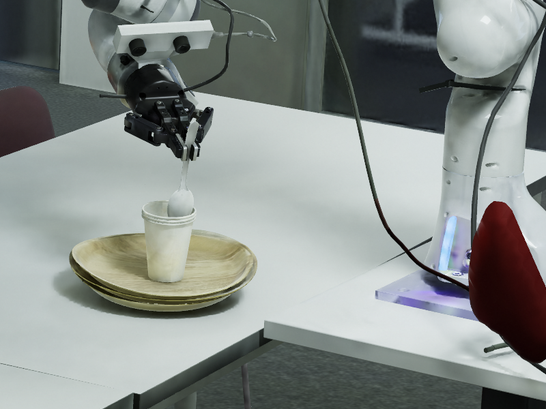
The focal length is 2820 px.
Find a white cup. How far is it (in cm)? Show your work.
Location: (168, 250)
Endpoints: (145, 237), (188, 246)
Size in the image = sqrt((188 - 145)**2 + (246 - 237)**2) = 44 px
Actual size ~ 6.0 cm
Distance from the camera = focal length * actual size / size in the image = 2820 * 6.0 / 44 = 384.5 cm
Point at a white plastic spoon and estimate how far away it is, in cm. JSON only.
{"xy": [177, 202], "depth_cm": 376.8}
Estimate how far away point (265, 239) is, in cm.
411.8
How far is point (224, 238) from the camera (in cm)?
390.9
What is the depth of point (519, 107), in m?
3.770
